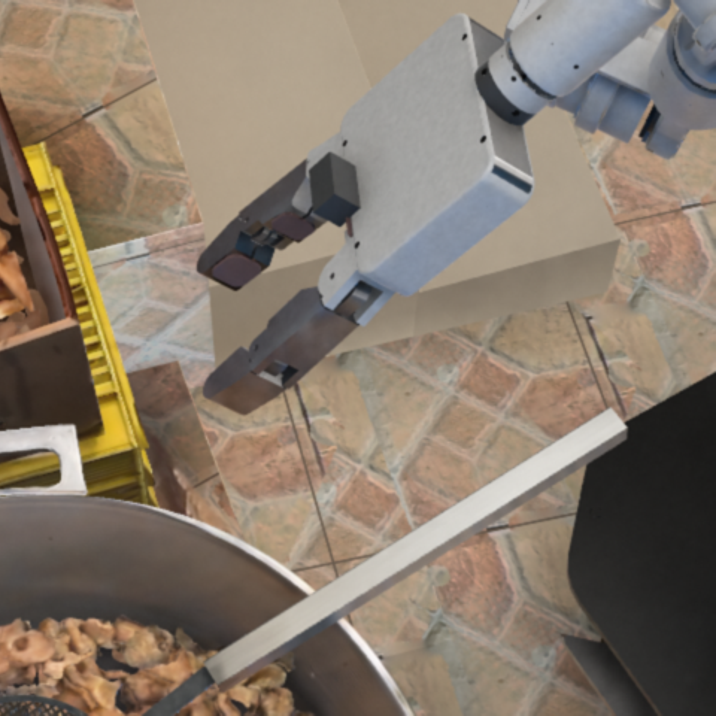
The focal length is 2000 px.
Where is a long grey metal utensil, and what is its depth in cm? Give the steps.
Pixel: (387, 572)
Edges: (374, 554), (393, 585)
Size in pixels = sqrt((393 - 374)**2 + (585 - 554)**2) = 36 px
True size ~ 2.7 cm
Distance = focal length * true size / size in pixels = 2000 * 2.7 / 36 = 150.0 cm
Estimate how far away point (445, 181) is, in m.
1.262
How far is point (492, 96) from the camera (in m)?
1.261
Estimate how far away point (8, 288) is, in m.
1.716
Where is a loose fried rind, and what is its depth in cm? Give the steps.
Pixel: (30, 649)
Edges: (28, 665), (37, 629)
Size in pixels = sqrt((37 - 28)**2 + (665 - 629)**2) = 37 px
True size ~ 2.9 cm
Distance = focal length * true size / size in pixels = 2000 * 2.9 / 37 = 156.8 cm
